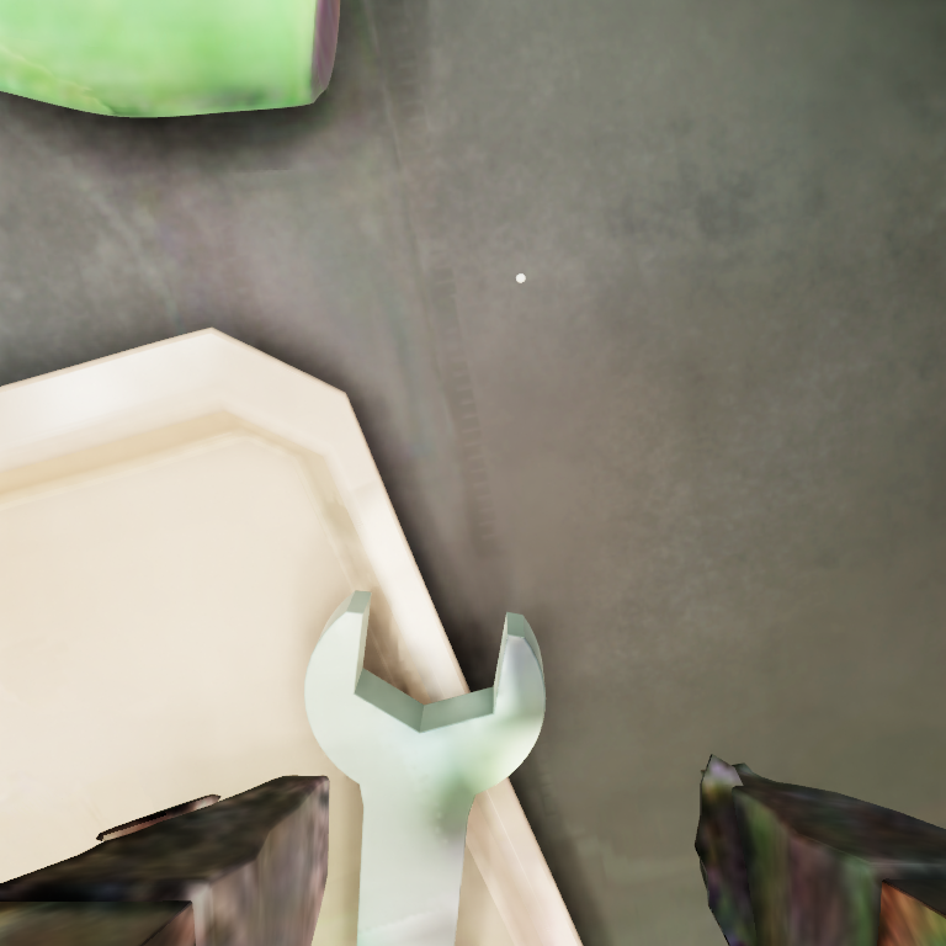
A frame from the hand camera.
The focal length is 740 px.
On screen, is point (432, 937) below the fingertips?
yes
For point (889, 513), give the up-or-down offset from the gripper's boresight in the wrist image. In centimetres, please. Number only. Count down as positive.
-0.6
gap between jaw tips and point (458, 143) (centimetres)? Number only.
11.0
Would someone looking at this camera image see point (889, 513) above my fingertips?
yes
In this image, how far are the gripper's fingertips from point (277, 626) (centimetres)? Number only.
8.2
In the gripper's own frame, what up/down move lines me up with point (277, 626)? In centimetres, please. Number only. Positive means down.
1.2
